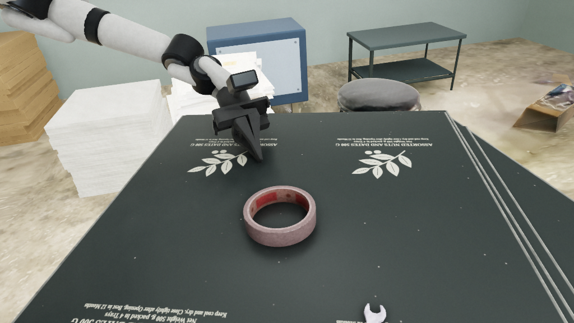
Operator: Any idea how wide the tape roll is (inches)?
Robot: 3.6
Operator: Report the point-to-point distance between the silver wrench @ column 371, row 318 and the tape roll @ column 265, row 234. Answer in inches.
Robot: 6.0
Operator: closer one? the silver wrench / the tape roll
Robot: silver wrench
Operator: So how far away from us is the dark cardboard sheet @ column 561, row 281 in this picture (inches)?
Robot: 14.7
